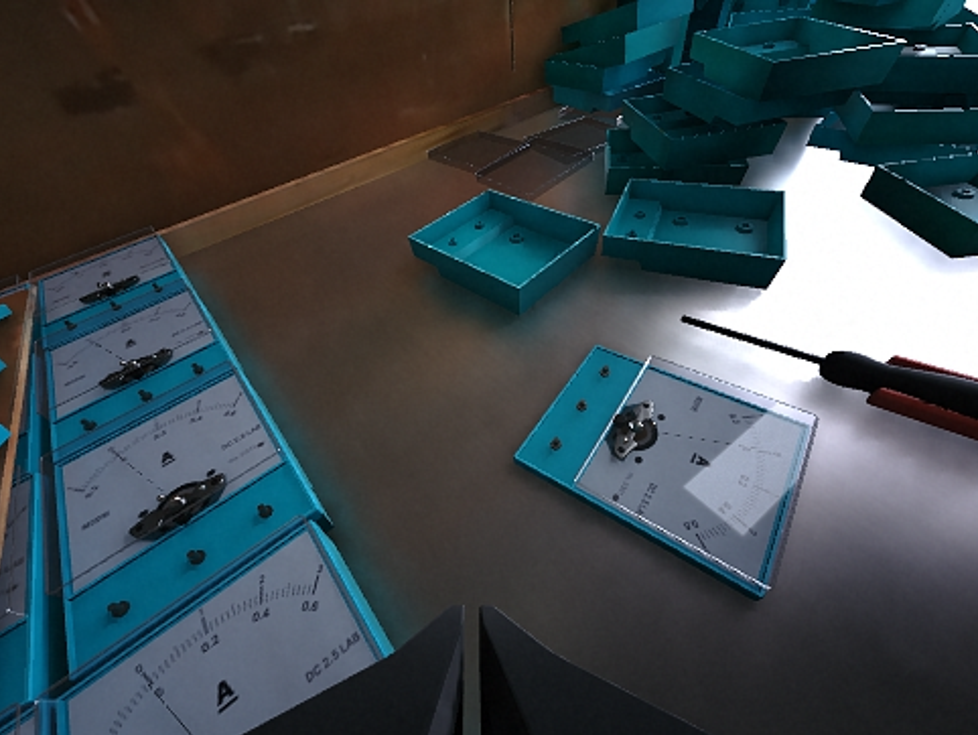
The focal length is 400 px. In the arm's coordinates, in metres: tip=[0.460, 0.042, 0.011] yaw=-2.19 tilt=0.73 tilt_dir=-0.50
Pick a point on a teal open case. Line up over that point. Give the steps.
Teal open case: pixel (688, 214)
Where the gripper would land: (496, 678)
Offset right in the picture ≈ 0.176 m
Offset up in the picture ≈ 0.315 m
Picture right, in the arm's axes = (cos(yaw), sin(yaw)) = (cos(-2.19), sin(-2.19)) = (-0.580, -0.814)
Picture up, in the arm's axes = (-sin(yaw), cos(yaw)) = (0.814, -0.580)
Move = offset right · picture right + offset up · picture up = 0.176 · (-0.580, -0.814) + 0.315 · (0.814, -0.580) = (0.154, -0.326) m
Target = tip + move = (0.460, 0.042) + (0.154, -0.326) = (0.614, -0.284) m
Length of the move = √(0.154² + (-0.326)²) = 0.361 m
Already lined up (within 0.02 m)? 0.361 ≥ 0.02, so no
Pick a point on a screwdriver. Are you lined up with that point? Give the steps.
Screwdriver: pixel (944, 405)
Where the gripper would land: (496, 678)
Offset right in the picture ≈ 0.212 m
Offset up in the picture ≈ 0.099 m
Picture right, in the arm's axes = (cos(yaw), sin(yaw)) = (cos(-2.19), sin(-2.19)) = (-0.580, -0.814)
Picture up, in the arm's axes = (-sin(yaw), cos(yaw)) = (0.814, -0.580)
Move = offset right · picture right + offset up · picture up = 0.212 · (-0.580, -0.814) + 0.099 · (0.814, -0.580) = (-0.042, -0.230) m
Target = tip + move = (0.460, 0.042) + (-0.042, -0.230) = (0.418, -0.188) m
Length of the move = √((-0.042)² + (-0.230)²) = 0.234 m
Lined up (within 0.02 m)? 0.234 ≥ 0.02, so no
